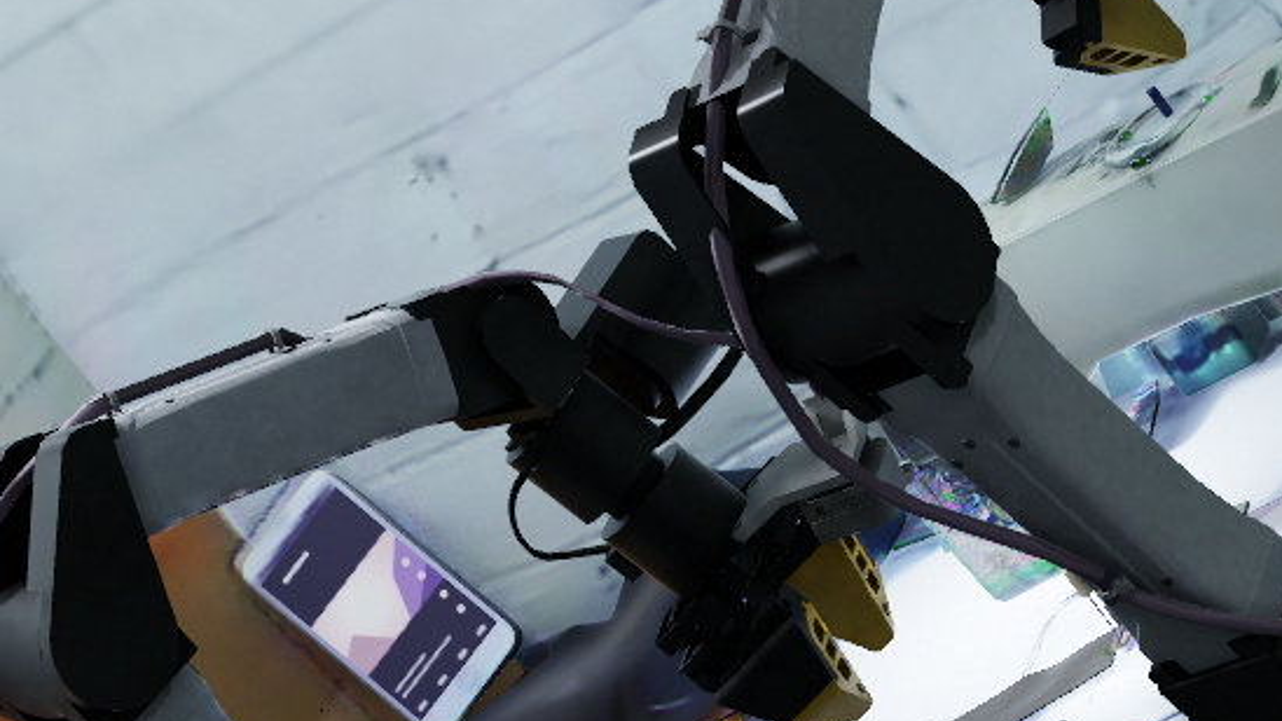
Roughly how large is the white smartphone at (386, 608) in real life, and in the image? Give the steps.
Actual size ≈ 15.7 cm
Edge pixels: (278, 517), (484, 690)
Size in pixels = √((484 − 278)² + (690 − 517)²) = 269 px
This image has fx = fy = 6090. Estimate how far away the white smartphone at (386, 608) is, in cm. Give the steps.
Depth = focal length × actual size ÷ size in pixels = 6090 × 15.7 ÷ 269 = 355.4 cm
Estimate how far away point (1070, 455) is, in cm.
242.3
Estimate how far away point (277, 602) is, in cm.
347.9
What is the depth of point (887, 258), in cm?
234.5
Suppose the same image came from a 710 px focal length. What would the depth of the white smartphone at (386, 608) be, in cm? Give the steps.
Depth = focal length × actual size ÷ size in pixels = 710 × 15.7 ÷ 269 = 41.4 cm
